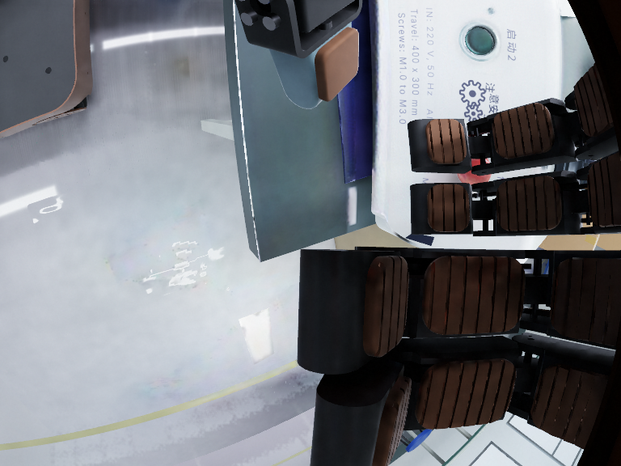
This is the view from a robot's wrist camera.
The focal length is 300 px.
**dist the spot at [162, 182] to the green start button seen at [475, 41] (cm)? Just the number.**
85.8

**ok so the green start button seen at [475, 41] and the spot at [57, 72], which one is further away from the camera in this shot**
spot at [57, 72]

**Please tell me the depth of the spot at [334, 150] as seen from the camera. I need it in cm. Just the number.**
22.3

**Along the viewing direction, how far away is the spot at [162, 182] (cm)? Just the number.**
80.6

**Can you tell if the spot at [520, 10] is more than 5 centimeters away from the camera? (Y/N)**
Y.

